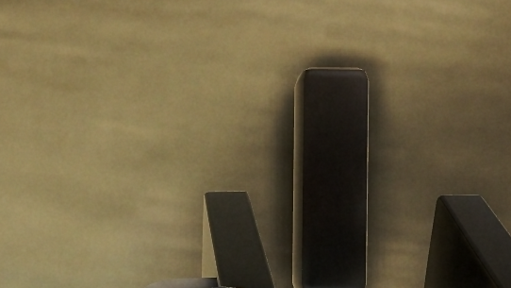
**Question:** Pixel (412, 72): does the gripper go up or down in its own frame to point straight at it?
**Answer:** Up.

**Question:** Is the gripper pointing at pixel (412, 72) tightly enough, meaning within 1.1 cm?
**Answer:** No.

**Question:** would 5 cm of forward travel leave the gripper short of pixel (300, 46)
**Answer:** No.

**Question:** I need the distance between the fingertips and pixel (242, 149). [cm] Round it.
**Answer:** 3 cm.

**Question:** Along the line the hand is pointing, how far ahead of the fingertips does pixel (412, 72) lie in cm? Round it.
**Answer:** 4 cm.

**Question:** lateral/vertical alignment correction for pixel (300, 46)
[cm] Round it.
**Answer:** 0 cm to the left and 2 cm up.

